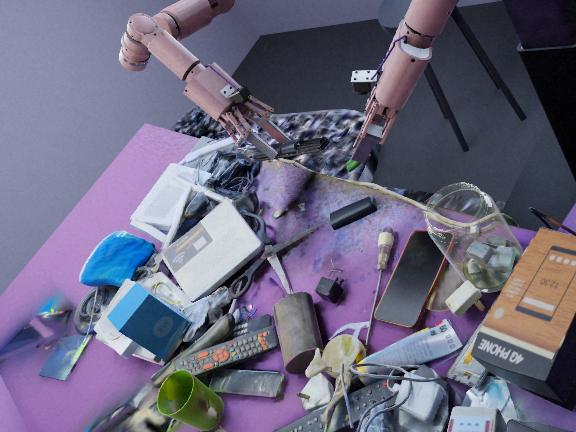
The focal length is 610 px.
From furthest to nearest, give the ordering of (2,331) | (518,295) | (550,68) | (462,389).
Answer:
(2,331)
(550,68)
(462,389)
(518,295)

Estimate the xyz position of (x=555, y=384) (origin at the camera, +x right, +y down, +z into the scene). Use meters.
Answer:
(0.274, 0.173, 0.635)

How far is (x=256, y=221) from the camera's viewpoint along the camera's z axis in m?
1.23

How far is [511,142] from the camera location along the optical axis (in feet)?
8.04

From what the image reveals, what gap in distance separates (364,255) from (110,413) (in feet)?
1.88

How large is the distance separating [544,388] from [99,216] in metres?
1.30

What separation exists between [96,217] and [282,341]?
91.6 centimetres

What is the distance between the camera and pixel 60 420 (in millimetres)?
1220

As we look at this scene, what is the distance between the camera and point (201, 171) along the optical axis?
1.31m

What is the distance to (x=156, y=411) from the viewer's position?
1.08 m

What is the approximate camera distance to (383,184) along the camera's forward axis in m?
2.72

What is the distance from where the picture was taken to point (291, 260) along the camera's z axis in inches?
43.84

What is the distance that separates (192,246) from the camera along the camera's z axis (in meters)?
1.18

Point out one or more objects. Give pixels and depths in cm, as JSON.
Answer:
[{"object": "crumpled tissue", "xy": [207, 306], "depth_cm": 111.2}, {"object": "white router", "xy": [214, 239], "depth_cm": 117.1}, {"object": "clear glass jar", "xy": [467, 227], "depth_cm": 74.5}, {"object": "black elongated case", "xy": [345, 214], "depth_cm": 108.0}, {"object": "black remote", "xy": [244, 379], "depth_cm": 98.8}]

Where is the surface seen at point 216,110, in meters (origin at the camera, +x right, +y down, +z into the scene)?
(-0.127, -0.188, 1.076)

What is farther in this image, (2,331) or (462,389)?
(2,331)

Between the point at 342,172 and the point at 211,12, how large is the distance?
1.54 meters

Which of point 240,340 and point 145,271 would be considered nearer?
point 240,340
